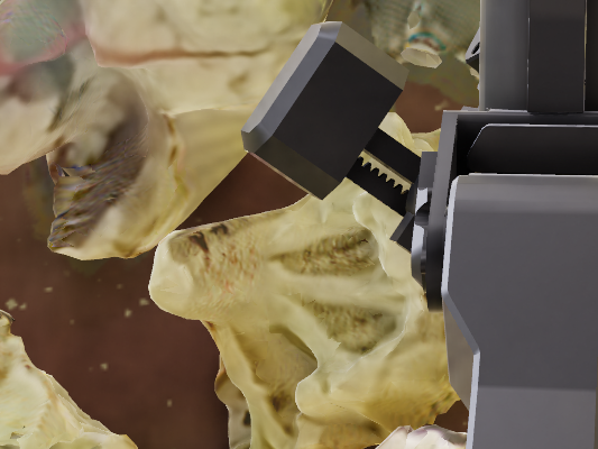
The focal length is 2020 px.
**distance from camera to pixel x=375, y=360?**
86 cm

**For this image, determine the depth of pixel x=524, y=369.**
60 cm

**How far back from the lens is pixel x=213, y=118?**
95 cm

